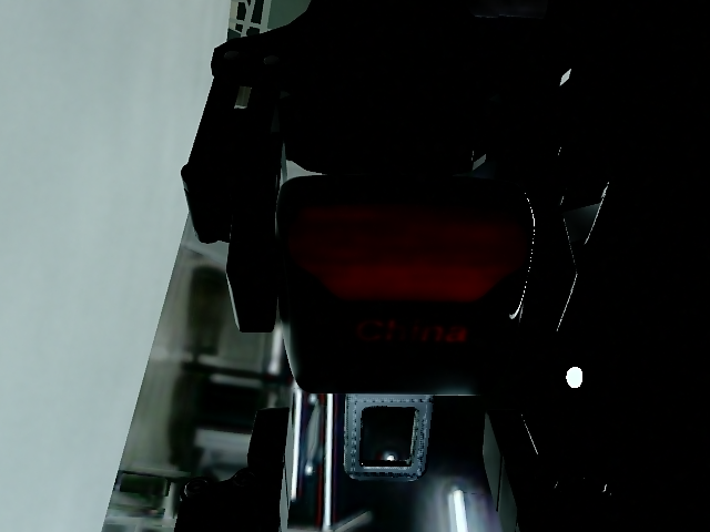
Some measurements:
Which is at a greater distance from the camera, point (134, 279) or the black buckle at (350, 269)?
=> point (134, 279)
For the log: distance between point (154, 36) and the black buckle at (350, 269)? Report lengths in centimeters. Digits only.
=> 78.8
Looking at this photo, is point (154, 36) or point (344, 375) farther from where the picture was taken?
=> point (154, 36)
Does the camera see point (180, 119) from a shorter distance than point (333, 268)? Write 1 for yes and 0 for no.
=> 0
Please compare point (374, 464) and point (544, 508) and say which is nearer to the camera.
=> point (544, 508)
